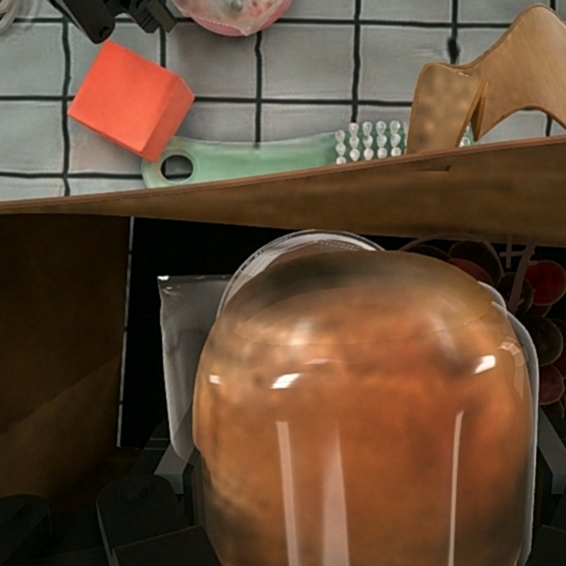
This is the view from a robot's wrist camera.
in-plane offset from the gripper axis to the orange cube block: left: 0.112 meters, then up: 0.073 meters
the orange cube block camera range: 0.313 meters
